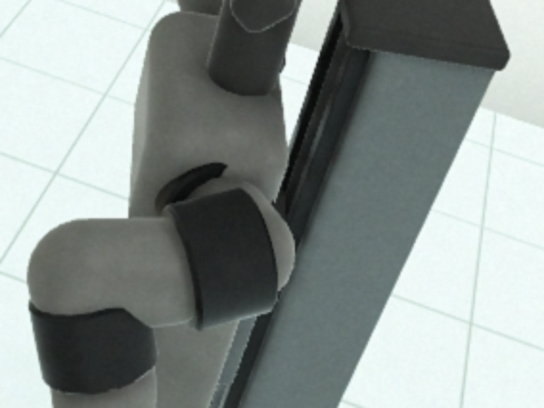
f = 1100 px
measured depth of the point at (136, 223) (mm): 795
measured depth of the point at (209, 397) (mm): 1078
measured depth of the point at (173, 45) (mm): 917
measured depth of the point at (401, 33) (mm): 825
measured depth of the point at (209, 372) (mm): 1043
